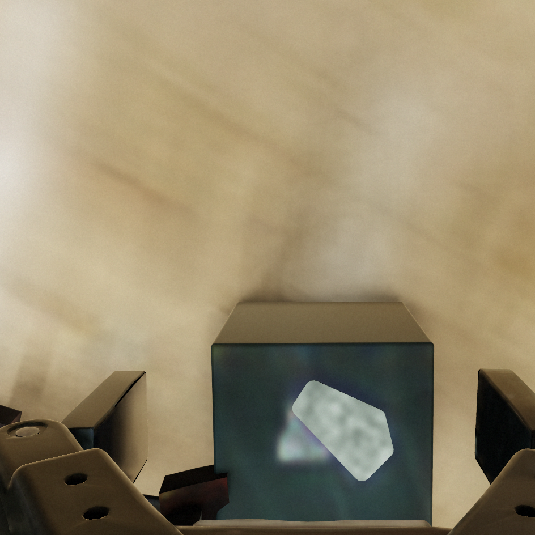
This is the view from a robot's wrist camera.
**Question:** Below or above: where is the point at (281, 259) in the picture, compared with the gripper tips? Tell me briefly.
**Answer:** In the picture, the point at (281, 259) is above the gripper tips.

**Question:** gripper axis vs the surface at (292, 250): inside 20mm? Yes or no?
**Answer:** no

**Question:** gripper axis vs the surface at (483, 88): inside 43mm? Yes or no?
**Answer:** no

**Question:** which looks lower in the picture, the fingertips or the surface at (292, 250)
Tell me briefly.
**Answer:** The fingertips are lower in the picture.

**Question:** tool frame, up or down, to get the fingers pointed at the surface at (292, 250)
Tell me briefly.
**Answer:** Move the gripper up.

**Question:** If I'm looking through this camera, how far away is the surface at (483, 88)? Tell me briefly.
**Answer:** Around 186mm.

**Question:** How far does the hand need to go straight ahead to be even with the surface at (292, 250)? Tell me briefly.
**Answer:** 40mm from the fingertips.

